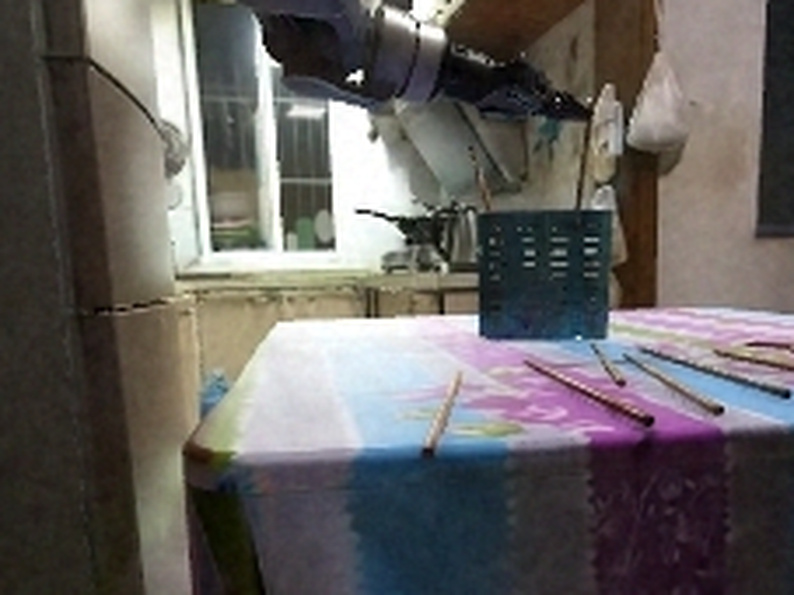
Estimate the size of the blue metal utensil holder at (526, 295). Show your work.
Physical size: about 14.1 cm
Edges: (545, 210), (545, 342)
Apparent size = 342 - 210 = 132 px
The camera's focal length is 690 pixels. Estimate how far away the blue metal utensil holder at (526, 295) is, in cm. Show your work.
Depth = focal length * physical size / apparent size = 690 * 14.1 / 132 = 73.7 cm
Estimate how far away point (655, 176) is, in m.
1.967
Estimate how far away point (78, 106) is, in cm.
96.7
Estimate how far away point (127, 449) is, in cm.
104.6
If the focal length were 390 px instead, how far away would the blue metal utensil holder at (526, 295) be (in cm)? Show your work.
Depth = focal length * physical size / apparent size = 390 * 14.1 / 132 = 41.7 cm
